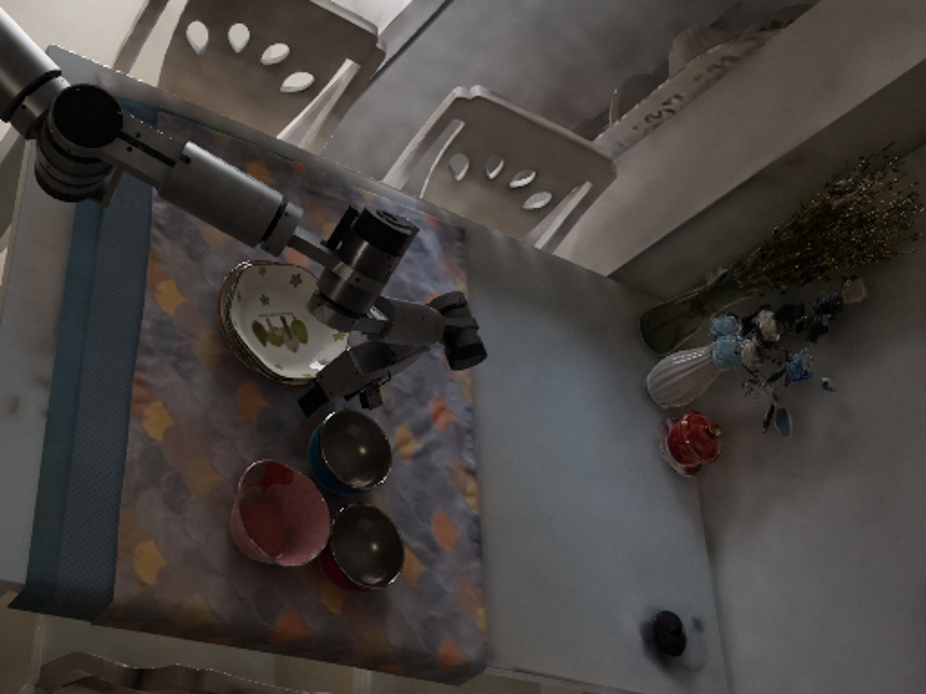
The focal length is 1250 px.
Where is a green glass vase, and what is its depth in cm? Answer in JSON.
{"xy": [706, 302], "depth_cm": 234.2}
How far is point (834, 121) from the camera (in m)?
2.081
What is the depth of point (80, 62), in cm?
187.6
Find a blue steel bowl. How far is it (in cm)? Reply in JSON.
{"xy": [349, 463], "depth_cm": 183.9}
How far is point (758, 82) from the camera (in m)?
2.257
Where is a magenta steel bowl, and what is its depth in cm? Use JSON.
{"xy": [348, 559], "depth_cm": 176.4}
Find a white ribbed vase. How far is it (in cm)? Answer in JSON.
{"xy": [666, 391], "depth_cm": 232.1}
